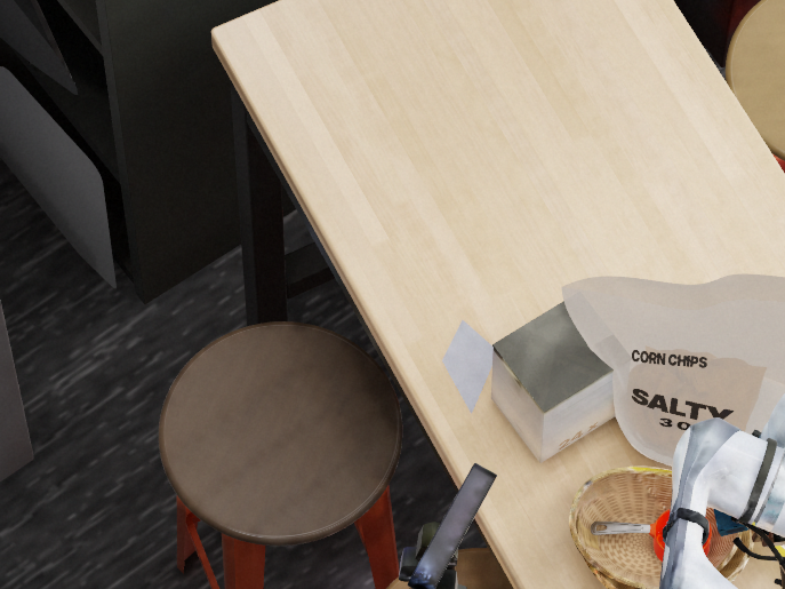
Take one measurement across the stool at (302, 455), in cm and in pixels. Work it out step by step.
Physical size ≈ 33.2 cm
Endpoints: (159, 455), (399, 455)
Size in the image = 399 - 159 = 240 px
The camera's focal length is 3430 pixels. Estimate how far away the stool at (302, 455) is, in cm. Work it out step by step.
Distance from the camera = focal length × physical size / size in the image = 3430 × 33.2 / 240 = 474.5 cm
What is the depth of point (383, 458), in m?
4.776
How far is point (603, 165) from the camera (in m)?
4.653
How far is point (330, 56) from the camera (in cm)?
471.4
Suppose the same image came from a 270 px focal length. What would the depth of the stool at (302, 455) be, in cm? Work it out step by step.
Distance from the camera = focal length × physical size / size in the image = 270 × 33.2 / 240 = 37.4 cm
